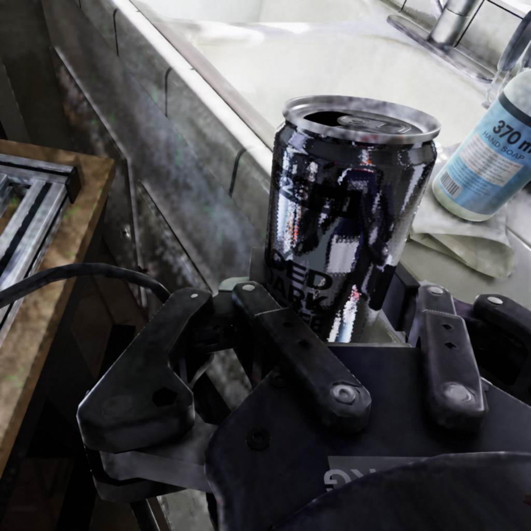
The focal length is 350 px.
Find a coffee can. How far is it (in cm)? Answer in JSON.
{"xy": [320, 191], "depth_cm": 10.9}
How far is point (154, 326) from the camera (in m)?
0.101
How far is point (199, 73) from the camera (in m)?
0.400
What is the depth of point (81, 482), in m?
0.798
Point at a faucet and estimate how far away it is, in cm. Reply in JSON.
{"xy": [411, 28], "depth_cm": 66.1}
